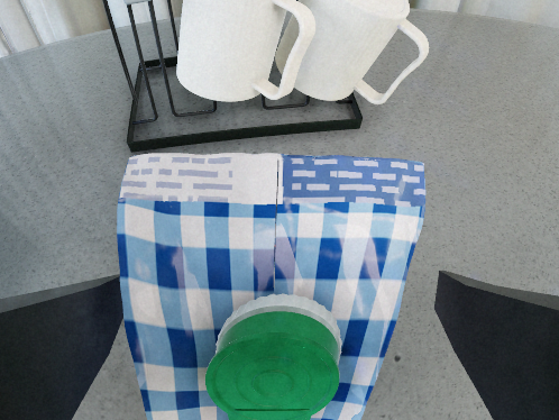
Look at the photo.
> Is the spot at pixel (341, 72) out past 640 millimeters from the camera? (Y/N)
N
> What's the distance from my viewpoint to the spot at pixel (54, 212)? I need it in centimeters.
I'd estimate 30.1 centimeters.
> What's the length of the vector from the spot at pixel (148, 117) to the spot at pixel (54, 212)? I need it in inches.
5.3 inches
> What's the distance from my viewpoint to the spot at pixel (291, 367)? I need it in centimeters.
It's roughly 7.5 centimeters from the lens.
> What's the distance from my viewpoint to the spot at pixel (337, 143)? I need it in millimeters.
It's 346 millimeters away.
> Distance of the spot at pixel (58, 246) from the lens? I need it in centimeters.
The camera is 28.5 centimeters from the spot at pixel (58, 246).
